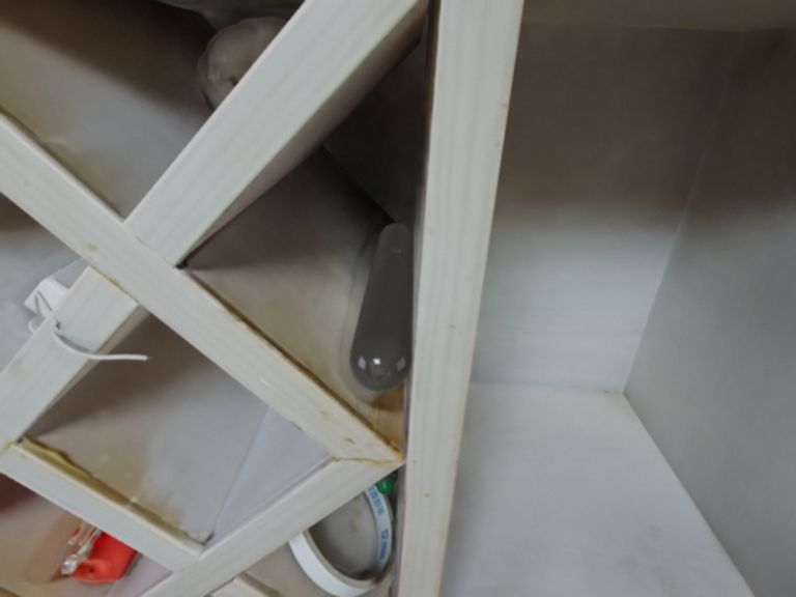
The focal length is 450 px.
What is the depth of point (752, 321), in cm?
31.7
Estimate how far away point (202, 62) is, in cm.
22.5
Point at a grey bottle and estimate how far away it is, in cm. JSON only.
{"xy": [391, 268], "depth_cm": 23.7}
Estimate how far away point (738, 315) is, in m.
0.331
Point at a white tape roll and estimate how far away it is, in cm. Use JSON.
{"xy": [321, 569], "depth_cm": 23.8}
